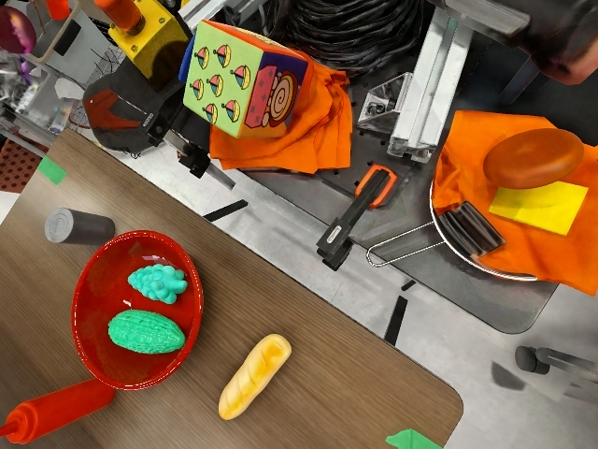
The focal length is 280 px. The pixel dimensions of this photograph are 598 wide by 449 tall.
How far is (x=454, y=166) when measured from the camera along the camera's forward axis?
0.861ft

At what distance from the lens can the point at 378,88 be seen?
294 mm

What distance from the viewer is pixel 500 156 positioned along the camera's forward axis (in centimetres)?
25.0

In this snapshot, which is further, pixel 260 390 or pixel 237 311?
pixel 237 311

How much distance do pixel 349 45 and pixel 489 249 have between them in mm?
237

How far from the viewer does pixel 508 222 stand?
265 mm

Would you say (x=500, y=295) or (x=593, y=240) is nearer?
(x=593, y=240)

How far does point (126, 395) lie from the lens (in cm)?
32.1

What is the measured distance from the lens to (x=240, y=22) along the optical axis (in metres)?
0.363

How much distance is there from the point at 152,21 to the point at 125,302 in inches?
13.79

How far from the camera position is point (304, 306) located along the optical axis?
0.992ft

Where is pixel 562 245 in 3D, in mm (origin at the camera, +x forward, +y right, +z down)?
(241, 210, 17)

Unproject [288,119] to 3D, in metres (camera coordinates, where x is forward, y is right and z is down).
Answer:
(0.298, -0.013, -0.111)

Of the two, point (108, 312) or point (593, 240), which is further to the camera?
point (108, 312)

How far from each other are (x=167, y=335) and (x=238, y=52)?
276 mm

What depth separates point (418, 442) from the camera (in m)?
0.262

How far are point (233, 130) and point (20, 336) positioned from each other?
42.1 centimetres
